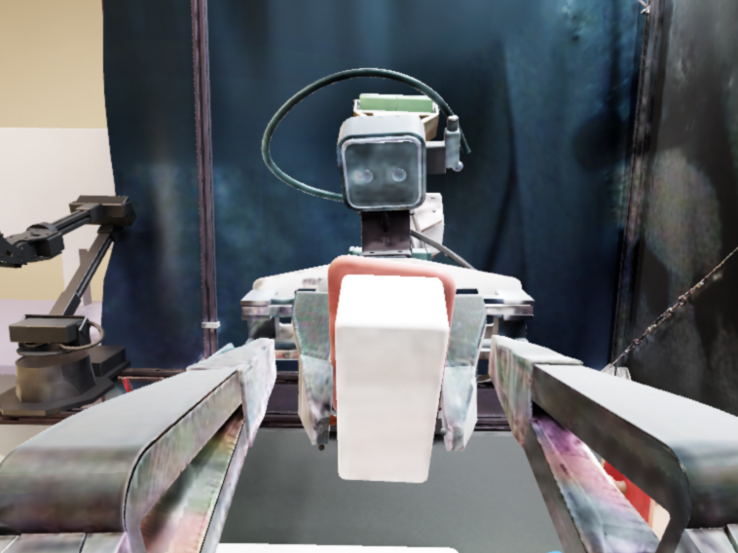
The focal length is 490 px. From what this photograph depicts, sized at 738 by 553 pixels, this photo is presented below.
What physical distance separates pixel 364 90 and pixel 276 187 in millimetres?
229

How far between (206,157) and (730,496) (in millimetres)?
871

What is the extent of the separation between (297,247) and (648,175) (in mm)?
621

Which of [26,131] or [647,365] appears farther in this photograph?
[26,131]

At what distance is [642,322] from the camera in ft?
2.77

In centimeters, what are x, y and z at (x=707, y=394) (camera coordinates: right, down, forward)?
(46.8, 16.4, 67.6)

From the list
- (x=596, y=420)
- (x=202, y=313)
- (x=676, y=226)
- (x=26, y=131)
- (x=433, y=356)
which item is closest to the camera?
(x=596, y=420)

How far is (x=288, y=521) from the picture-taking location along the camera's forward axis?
1.726 feet

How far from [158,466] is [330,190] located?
33.84 inches

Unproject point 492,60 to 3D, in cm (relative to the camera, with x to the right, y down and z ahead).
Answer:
(20.8, -36.4, 82.5)

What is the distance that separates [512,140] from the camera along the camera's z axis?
2.778 feet

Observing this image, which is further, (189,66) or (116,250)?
(116,250)

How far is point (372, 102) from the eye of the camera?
592 millimetres

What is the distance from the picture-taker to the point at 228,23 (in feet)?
2.74

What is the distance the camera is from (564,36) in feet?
2.66

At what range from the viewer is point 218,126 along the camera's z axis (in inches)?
33.53

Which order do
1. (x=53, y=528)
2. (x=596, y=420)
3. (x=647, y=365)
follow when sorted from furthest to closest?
(x=647, y=365) → (x=596, y=420) → (x=53, y=528)

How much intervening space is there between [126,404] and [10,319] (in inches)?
67.15

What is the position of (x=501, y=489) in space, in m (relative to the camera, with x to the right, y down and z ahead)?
(0.160, 0.256, 0.588)

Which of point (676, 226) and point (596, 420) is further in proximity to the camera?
point (676, 226)

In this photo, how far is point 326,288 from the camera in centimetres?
26.2

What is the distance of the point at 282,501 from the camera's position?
0.56m
